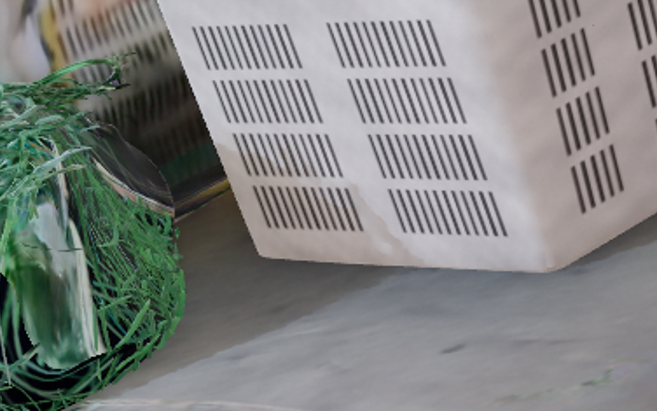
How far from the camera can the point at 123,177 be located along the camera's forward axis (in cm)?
400.1

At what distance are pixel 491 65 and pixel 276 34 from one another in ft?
0.956

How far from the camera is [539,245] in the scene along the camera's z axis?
3510 millimetres

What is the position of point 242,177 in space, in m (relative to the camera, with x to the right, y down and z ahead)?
(-0.089, -0.029, 3.814)

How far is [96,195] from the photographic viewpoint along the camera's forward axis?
12.312 ft

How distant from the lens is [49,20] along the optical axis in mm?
4044

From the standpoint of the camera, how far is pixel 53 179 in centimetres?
366.1

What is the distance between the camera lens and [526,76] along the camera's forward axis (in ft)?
11.384

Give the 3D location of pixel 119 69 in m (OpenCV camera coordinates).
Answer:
(-0.226, -0.147, 4.002)

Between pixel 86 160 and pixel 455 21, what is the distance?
58.5cm

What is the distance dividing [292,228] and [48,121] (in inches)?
10.93

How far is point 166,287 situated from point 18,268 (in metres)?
0.233

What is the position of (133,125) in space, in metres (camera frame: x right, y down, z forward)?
(-0.217, -0.090, 4.124)

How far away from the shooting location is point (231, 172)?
3824mm

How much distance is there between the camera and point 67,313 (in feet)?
11.769

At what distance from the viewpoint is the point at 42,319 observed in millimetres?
3571
